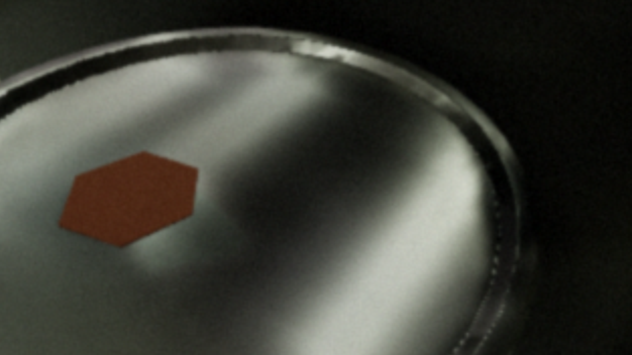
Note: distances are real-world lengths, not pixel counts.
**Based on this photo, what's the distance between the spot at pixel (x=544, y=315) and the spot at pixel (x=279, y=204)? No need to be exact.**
9 cm

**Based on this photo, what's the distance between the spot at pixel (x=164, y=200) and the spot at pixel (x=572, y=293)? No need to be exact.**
10 cm

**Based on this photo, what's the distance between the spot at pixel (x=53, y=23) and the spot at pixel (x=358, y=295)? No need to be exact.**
15 cm

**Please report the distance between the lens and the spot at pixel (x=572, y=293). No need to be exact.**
11 cm

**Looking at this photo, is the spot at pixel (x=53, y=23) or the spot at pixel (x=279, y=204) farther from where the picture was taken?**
the spot at pixel (x=53, y=23)

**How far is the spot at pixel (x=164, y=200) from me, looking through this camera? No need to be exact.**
8 cm

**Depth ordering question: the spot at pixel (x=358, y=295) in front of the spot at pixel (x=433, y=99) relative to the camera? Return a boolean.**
true

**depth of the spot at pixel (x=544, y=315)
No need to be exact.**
13 cm

